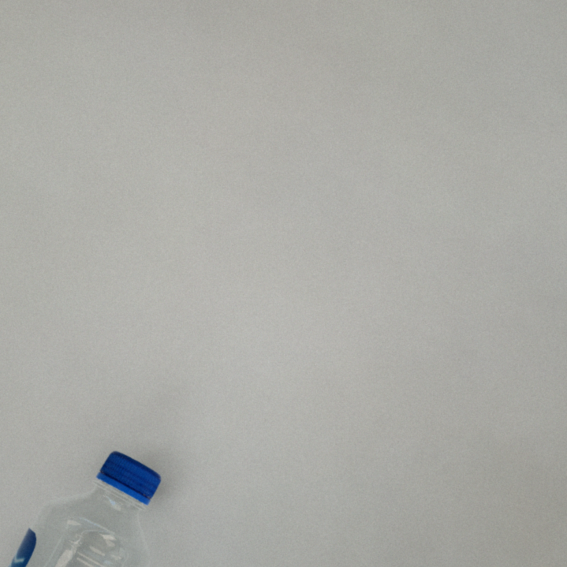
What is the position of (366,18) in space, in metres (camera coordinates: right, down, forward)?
(0.069, -0.221, 0.545)

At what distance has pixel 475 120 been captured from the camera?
1.645 feet

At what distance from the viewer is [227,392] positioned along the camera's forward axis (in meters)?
0.411

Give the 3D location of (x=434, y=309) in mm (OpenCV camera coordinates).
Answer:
(100, 17, 435)

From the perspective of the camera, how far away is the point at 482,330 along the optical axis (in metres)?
0.429

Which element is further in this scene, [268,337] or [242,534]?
[268,337]

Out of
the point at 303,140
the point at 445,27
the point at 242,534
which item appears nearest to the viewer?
the point at 242,534

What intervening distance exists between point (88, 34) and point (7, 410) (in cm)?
31.0

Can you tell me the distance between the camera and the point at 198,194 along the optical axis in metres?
0.472

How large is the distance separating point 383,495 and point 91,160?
0.309 metres

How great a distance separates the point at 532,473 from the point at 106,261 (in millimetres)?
304

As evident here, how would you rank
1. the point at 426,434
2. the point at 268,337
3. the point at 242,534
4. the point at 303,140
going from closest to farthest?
the point at 242,534 < the point at 426,434 < the point at 268,337 < the point at 303,140

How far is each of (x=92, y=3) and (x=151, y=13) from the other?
0.166 ft

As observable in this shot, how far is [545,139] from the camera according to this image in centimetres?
49.4

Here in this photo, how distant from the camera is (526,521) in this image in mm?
379

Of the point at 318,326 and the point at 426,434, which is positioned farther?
the point at 318,326

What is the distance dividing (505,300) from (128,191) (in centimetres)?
27.3

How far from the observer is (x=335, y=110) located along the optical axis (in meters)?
0.505

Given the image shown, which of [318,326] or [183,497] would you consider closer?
[183,497]

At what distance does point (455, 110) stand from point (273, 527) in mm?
332

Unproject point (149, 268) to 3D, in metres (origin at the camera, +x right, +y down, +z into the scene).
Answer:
(-0.091, -0.010, 0.447)

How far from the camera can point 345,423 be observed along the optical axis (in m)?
0.403

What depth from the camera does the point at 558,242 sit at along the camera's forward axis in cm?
45.7
